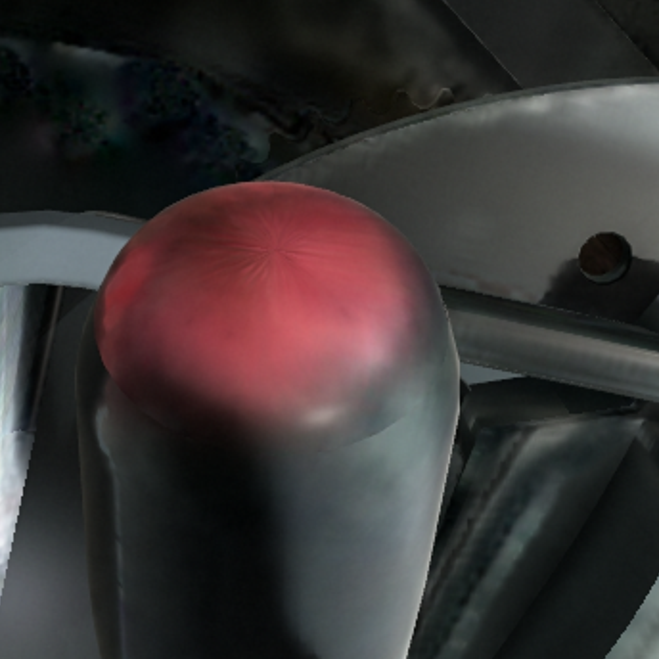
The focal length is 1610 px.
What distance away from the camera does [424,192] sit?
195 millimetres

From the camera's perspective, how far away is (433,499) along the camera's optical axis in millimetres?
108

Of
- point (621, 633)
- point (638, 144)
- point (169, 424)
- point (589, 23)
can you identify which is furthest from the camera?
point (589, 23)

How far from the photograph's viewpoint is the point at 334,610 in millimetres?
108

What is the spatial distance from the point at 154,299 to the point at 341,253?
0.012 meters

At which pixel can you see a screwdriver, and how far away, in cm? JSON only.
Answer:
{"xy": [303, 518], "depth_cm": 9.9}

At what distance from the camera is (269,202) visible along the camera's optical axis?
0.104m

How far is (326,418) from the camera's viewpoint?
96mm

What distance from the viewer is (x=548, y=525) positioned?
187mm

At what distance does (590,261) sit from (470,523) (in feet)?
0.873

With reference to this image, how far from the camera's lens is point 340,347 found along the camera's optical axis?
97 millimetres

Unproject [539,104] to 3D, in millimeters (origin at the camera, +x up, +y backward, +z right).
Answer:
(27, -193, 25)

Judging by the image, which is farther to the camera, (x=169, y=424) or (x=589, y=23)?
(x=589, y=23)

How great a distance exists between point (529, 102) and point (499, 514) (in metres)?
0.049

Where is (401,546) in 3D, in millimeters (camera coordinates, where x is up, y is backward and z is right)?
(-14, -107, 5)

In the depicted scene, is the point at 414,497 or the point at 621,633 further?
the point at 621,633

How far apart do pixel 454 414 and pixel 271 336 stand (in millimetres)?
16

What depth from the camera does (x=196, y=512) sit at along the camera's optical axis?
3.91 inches
